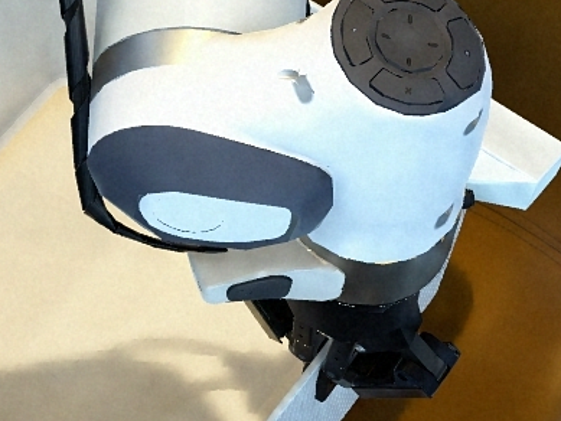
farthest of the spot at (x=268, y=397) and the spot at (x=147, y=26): The spot at (x=268, y=397)
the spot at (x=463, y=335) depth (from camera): 1.95 m
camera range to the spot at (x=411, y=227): 1.51 m
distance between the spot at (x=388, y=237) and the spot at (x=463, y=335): 0.44 m
